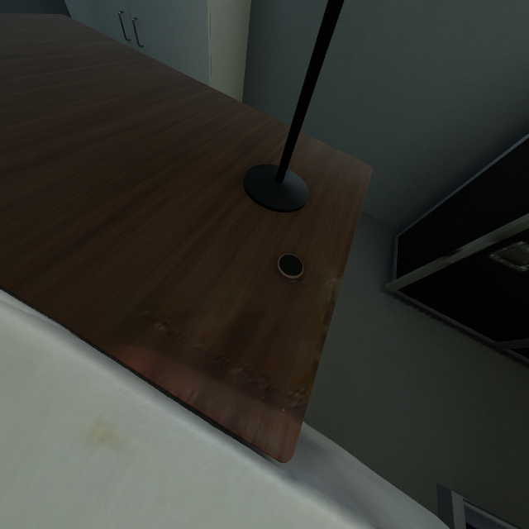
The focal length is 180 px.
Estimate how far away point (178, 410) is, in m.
0.175
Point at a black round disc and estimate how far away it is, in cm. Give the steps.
Location: (294, 265)
Edges: (277, 266), (303, 266)
Apparent span = 303 - 277 = 26 px
Actual span ~ 4.5 cm
Depth = focal length * actual span / apparent span = 180 * 4.5 / 26 = 31.2 cm
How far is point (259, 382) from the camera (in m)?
0.221
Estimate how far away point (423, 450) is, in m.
0.847
